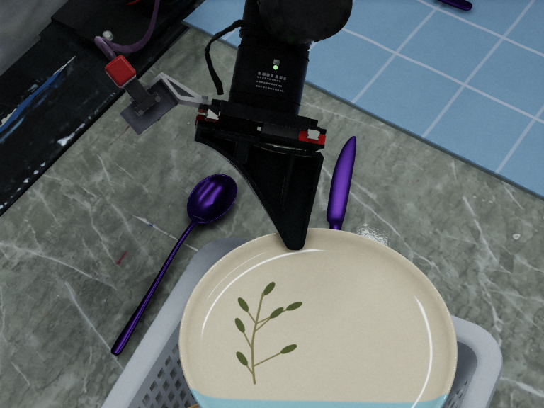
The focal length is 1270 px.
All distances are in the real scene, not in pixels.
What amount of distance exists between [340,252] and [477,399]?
0.16 m

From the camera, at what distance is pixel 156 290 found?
118.0cm

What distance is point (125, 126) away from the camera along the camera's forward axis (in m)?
1.30

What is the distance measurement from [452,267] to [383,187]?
0.11 metres

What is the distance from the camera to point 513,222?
3.979 ft

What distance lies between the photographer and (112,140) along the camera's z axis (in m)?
1.29

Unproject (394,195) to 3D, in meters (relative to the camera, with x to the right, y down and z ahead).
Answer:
(0.119, -0.009, 1.238)

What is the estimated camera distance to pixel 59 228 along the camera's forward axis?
1.23 meters

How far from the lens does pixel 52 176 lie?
1.27 meters

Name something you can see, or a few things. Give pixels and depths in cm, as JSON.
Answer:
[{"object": "purple spoon", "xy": [201, 206], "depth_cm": 123.4}, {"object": "purple knife", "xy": [347, 151], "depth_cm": 127.0}]

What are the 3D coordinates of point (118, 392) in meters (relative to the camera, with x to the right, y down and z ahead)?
(-0.119, 0.146, 0.984)

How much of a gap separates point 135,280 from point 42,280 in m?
0.09

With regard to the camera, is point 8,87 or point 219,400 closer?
point 219,400

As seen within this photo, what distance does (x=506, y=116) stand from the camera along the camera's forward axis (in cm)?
129.2

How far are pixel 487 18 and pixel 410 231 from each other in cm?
30.1

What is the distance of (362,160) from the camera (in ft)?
4.15

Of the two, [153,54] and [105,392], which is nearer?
[105,392]
